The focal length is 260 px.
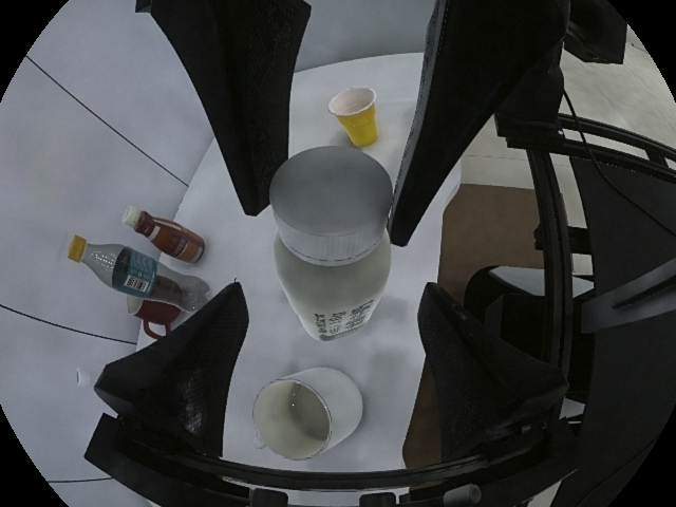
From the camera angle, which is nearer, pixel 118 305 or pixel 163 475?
pixel 163 475

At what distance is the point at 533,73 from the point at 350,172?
1.026 feet

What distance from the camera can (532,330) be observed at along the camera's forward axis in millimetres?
439

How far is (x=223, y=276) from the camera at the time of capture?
1.293 feet

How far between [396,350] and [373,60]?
2.016ft

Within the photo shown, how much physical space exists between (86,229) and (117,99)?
10.89 inches

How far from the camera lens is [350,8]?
0.406 meters

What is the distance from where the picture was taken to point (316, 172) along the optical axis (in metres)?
0.077

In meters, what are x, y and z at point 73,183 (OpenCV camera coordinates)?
(-0.497, -0.132, 0.279)

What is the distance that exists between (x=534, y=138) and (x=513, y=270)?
0.545m

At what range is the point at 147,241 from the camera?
18.09 inches

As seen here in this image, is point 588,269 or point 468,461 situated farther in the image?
point 588,269

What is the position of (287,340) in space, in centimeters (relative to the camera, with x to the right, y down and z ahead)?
(-6.5, 11.4, 31.5)

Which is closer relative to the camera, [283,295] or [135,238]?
[283,295]

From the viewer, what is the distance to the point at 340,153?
8.2 cm

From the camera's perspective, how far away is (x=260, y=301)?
1.152 ft

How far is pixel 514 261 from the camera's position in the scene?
0.849 metres

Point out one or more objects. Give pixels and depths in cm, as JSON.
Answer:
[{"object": "paper cup", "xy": [352, 104], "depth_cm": 36.2}, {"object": "white cup", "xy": [287, 427], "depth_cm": 23.9}, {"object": "brown coffee bottle", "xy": [177, 242], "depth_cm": 37.3}, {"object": "white milk bottle", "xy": [329, 220], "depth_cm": 6.9}]
